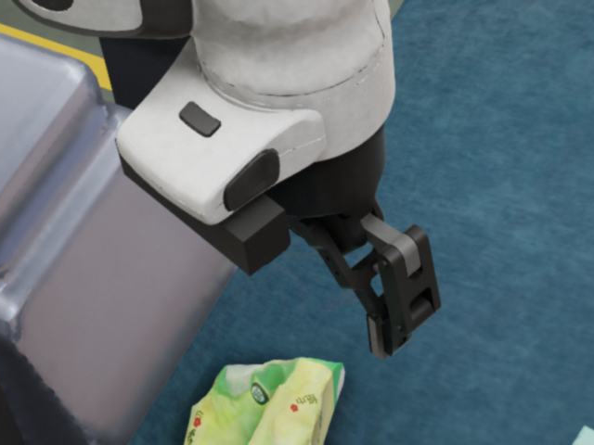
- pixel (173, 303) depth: 5 ft.
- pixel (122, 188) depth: 5 ft.
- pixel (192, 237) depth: 5 ft.
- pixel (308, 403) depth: 4 ft.
